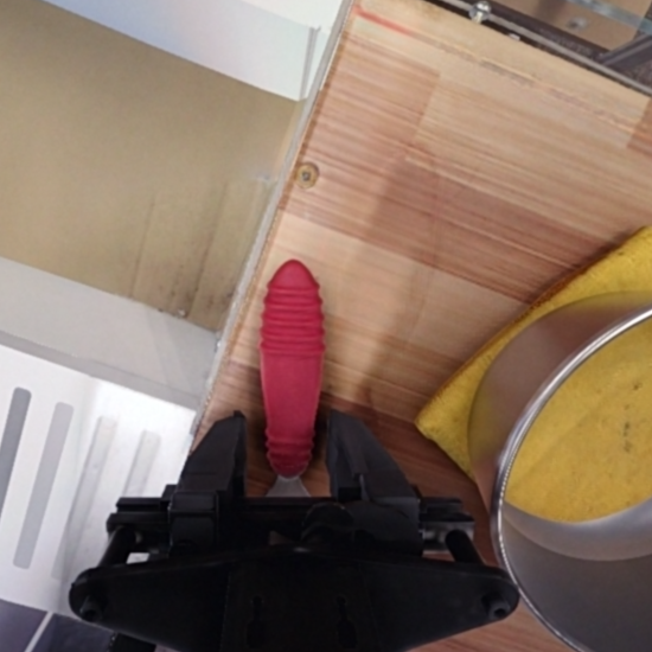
From the fingertips, the distance to point (550,89) comes to 6.0in.
The along-axis distance from the fingertips to point (461,635) works out to 0.3in.
The camera sees point (416,30) at a depth of 5.1in.
To center point (461,635) on the tool axis, the gripper moves 3.2in to the right and 4.0in down.
Seen from the wrist camera, point (416,30) is offset from the fingertips by 1.6in to the right.
